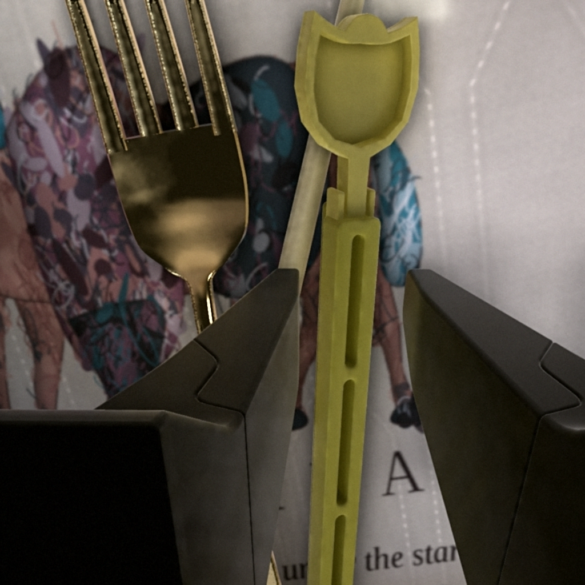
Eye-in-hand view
[INFO] the gold fork seen at [177, 189] camera distance: 4.7 inches
[INFO] the yellow plastic utensil seen at [338, 91] camera distance: 4.2 inches
[INFO] the surface at [308, 141] camera distance: 4.5 inches
[INFO] the surface at [453, 370] camera distance: 3.2 inches
[INFO] the surface at [210, 267] camera distance: 4.8 inches
[INFO] the surface at [148, 117] camera distance: 4.5 inches
